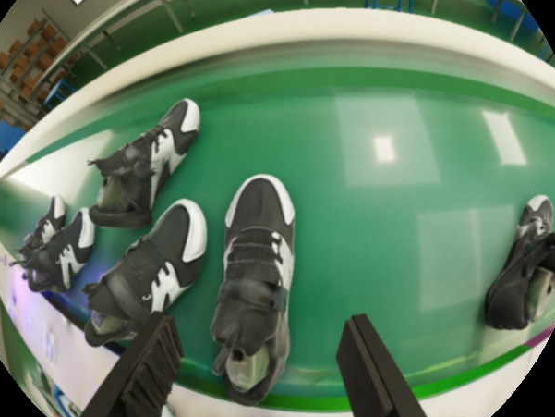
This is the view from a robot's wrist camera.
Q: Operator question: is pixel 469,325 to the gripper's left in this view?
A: no
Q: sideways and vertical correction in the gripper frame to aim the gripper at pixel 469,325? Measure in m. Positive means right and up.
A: 0.267, -0.121
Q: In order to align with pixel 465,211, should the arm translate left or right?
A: right
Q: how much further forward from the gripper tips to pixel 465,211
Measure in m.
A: 0.138
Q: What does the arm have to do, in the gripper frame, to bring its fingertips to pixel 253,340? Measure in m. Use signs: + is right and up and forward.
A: -0.006, -0.045, 0.042
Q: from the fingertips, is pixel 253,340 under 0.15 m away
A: yes
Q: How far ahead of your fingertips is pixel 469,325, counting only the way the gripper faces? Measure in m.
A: 0.060
